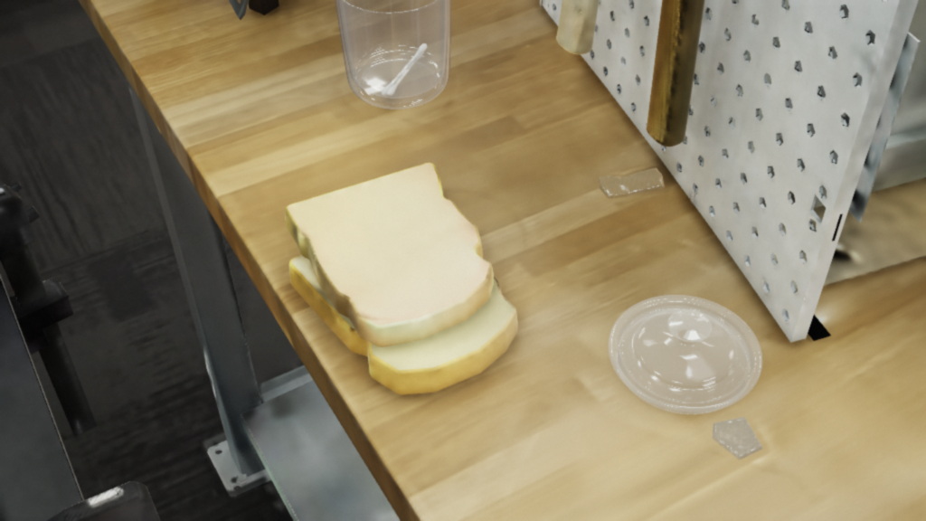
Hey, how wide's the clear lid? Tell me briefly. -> Just about 3.7 inches.
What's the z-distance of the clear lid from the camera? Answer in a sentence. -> Its depth is about 26.1 inches.
